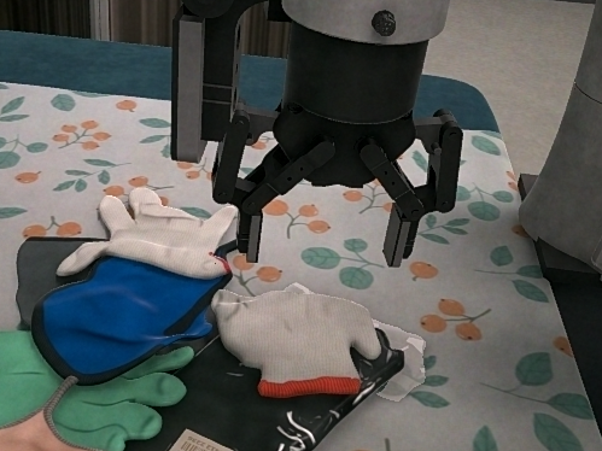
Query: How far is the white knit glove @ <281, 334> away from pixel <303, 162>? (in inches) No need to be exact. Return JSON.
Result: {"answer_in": 6}
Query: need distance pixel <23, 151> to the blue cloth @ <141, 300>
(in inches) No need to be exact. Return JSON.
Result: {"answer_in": 11}
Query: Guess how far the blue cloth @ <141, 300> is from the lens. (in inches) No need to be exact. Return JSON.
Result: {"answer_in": 24}
